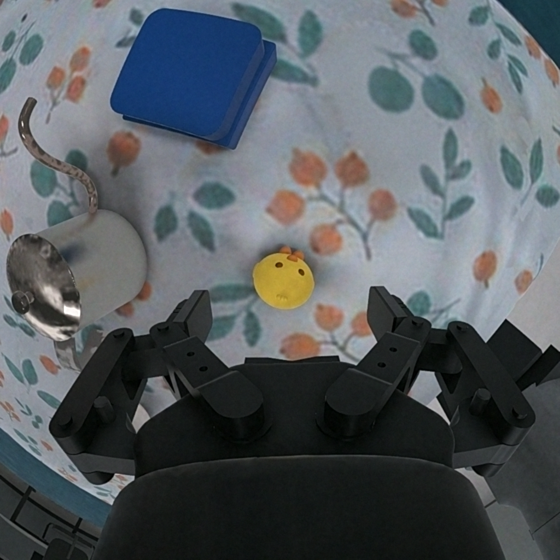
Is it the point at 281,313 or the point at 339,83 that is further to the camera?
the point at 281,313

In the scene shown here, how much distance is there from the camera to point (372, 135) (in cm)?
15.4

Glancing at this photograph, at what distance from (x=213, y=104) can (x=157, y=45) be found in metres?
0.048

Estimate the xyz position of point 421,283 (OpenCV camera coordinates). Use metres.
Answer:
(0.102, 0.002, 0.190)

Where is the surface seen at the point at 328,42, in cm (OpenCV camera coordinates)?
(3.0, -14.7, 13.2)

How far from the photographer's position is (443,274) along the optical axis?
187 millimetres

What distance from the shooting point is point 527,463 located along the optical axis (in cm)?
16.5

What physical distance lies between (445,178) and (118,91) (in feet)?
0.666

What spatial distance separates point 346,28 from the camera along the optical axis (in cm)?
12.7

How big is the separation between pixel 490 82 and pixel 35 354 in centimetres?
49.0

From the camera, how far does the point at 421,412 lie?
6.2 cm

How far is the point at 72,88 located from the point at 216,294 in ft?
0.643

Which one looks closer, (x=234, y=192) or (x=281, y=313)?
(x=234, y=192)

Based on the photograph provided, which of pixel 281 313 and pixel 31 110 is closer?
pixel 31 110

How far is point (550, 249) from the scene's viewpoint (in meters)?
0.173

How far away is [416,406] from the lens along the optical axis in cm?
6.5

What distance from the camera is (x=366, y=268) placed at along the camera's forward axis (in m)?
0.187

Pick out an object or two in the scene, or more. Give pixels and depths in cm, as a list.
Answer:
- pitcher lid (51, 299): 11.4 cm
- yellow toy bird (287, 274): 15.7 cm
- blue square block (204, 52): 10.1 cm
- silver metal pitcher (112, 264): 14.8 cm
